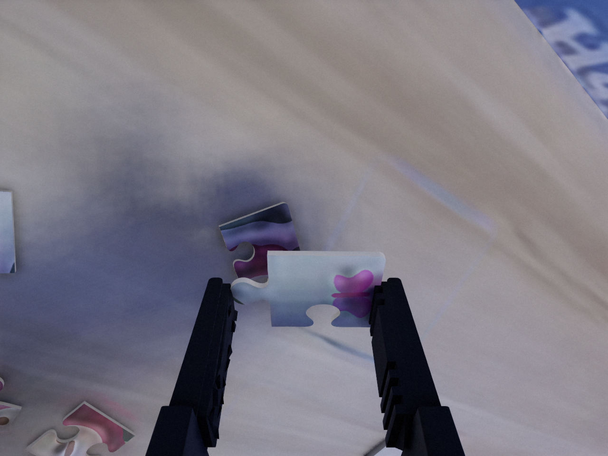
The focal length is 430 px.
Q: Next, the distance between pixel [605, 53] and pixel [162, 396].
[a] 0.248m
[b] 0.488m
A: [a] 0.248m
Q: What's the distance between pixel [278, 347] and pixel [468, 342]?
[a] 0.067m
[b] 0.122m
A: [b] 0.122m
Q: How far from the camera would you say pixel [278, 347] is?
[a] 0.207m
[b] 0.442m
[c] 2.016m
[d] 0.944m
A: [a] 0.207m
